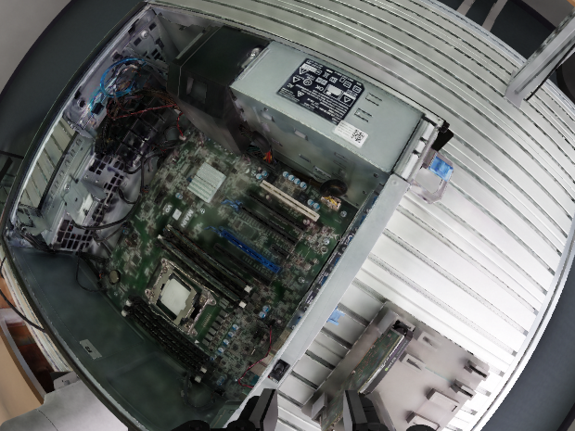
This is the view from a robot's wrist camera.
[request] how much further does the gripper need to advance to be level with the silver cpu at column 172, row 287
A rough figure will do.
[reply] About 20 cm
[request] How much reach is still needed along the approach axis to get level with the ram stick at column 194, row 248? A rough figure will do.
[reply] About 18 cm
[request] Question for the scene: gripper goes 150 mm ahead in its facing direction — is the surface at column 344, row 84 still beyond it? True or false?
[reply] False
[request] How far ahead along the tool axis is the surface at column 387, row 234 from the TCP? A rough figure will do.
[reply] About 24 cm
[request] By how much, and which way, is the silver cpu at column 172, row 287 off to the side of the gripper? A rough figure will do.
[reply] Left 19 cm
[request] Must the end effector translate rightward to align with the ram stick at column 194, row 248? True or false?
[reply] False
